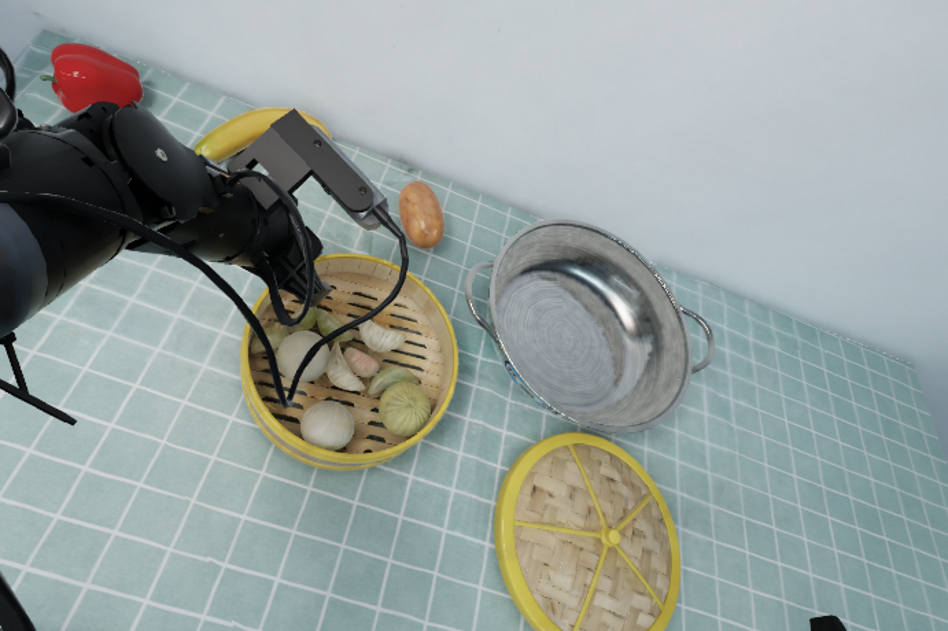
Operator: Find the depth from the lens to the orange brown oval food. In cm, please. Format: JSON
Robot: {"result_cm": 60.2}
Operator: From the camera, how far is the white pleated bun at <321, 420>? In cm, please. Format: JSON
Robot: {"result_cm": 42.9}
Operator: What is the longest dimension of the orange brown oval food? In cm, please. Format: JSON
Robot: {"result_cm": 9.0}
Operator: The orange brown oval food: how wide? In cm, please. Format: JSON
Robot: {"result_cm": 5.5}
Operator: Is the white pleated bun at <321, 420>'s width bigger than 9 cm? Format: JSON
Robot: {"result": false}
